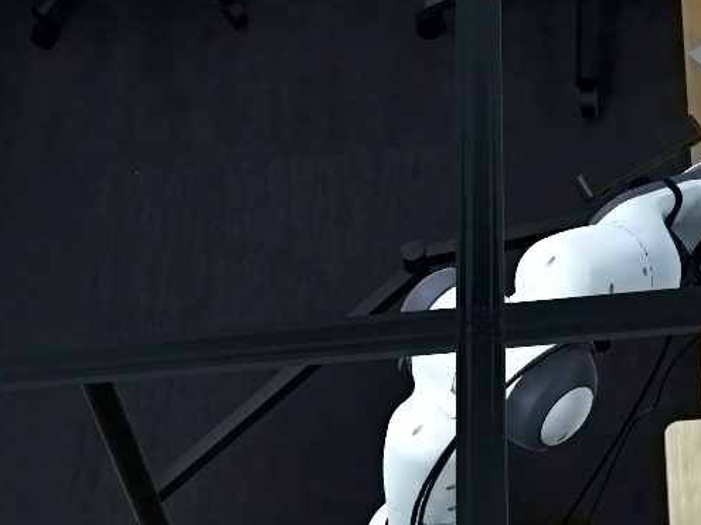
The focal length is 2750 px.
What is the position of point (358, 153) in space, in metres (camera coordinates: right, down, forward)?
(0.015, -0.194, 4.896)

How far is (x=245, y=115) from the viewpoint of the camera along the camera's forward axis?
196.95 inches

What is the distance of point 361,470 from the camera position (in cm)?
445.9

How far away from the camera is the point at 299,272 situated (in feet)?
15.57

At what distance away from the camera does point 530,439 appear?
8.563ft

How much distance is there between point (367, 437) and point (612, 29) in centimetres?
96.7

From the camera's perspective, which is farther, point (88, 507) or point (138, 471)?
point (88, 507)

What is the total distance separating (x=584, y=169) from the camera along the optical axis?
4784 millimetres

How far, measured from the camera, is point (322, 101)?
4992mm

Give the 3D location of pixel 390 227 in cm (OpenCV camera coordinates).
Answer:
(6.9, -6.1, 477.6)

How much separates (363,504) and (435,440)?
70.48 inches

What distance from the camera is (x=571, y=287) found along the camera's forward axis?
264.0 cm

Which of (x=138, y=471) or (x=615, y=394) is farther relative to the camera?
(x=615, y=394)

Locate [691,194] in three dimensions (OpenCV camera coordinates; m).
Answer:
(0.358, -0.071, 2.892)

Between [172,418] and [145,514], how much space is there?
141.7cm

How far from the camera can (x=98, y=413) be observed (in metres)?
3.03

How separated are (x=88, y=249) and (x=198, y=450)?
5.564 ft

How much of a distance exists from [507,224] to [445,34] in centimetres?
47.8

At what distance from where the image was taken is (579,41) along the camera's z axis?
4837 mm

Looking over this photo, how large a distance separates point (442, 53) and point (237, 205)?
0.49 metres
